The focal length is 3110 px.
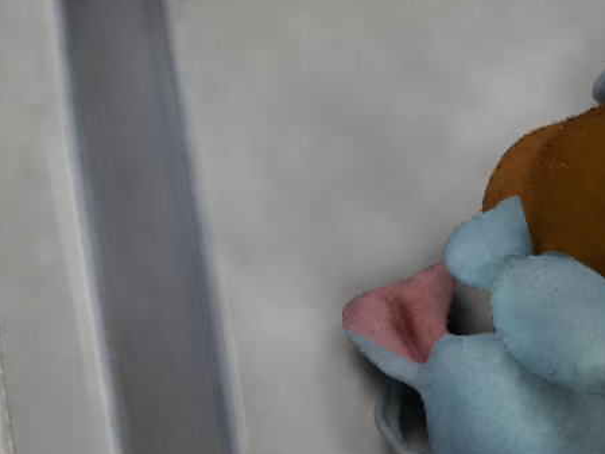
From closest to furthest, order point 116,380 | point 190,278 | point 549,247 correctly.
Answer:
point 116,380, point 549,247, point 190,278

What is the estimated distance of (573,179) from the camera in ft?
1.473

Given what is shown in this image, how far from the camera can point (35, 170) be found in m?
0.420

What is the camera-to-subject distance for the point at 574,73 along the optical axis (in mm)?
492

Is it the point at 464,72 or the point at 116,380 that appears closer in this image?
the point at 116,380

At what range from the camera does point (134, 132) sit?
1.506 feet

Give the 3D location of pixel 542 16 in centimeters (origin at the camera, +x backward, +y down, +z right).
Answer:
(-49.5, -3.3, 3.8)

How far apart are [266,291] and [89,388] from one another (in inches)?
3.08

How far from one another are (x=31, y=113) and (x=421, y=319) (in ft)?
0.246

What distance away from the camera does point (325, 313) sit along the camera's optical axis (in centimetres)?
48.3

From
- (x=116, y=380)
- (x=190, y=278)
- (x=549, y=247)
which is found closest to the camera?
(x=116, y=380)

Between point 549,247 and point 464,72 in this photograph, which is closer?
point 549,247

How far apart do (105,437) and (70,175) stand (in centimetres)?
3.7

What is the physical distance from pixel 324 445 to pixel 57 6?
8.8cm

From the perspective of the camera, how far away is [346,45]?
1.626 ft

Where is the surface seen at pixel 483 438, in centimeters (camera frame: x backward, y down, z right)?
(-44.8, 3.0, 2.6)

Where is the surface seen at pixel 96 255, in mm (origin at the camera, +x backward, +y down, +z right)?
(-417, 4, -28)

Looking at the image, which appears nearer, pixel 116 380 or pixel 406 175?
pixel 116 380

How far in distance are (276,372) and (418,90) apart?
51 mm

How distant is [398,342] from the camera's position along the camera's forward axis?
464 mm

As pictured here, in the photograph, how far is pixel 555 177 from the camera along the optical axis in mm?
451

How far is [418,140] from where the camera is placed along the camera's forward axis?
19.30 inches

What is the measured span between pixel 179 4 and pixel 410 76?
0.128 feet
